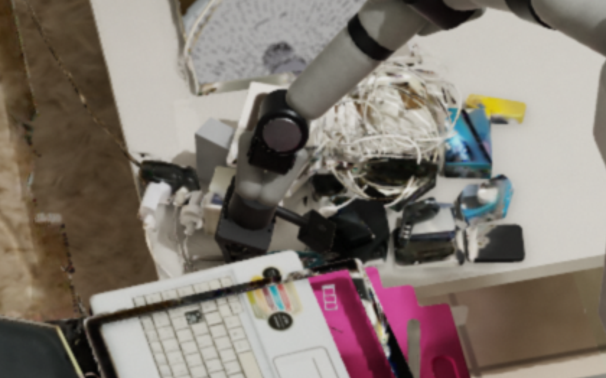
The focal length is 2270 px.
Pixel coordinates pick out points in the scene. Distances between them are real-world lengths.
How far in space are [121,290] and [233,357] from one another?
0.163m

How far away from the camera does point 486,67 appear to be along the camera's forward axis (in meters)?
3.181

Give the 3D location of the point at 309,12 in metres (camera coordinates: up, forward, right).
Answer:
(0.251, 3.235, 0.010)

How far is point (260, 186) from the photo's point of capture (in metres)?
2.795

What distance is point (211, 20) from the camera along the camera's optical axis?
322.3 cm

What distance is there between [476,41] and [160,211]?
21.42 inches

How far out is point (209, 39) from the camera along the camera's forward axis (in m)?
3.196

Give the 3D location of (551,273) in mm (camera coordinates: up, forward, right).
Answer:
(-110, 2938, 324)

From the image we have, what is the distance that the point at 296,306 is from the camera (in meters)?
2.609

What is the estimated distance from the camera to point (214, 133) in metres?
2.974

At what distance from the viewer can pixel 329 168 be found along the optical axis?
3.001 m

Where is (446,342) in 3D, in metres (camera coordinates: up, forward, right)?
(-0.178, 2.615, 0.166)

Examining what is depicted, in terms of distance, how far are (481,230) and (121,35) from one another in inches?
24.50

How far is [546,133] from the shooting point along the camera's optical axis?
308.8 centimetres

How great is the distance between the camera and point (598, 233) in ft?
9.708
